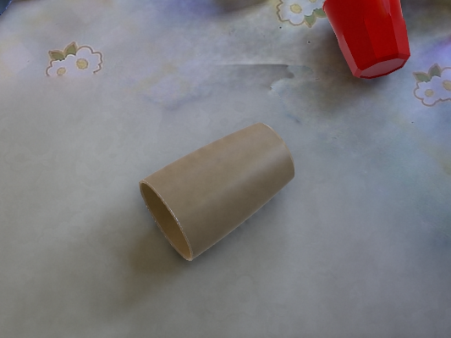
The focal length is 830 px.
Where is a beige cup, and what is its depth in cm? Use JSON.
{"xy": [190, 196], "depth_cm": 58.9}
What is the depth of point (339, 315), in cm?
62.9
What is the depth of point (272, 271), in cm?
64.0
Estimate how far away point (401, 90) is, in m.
0.699
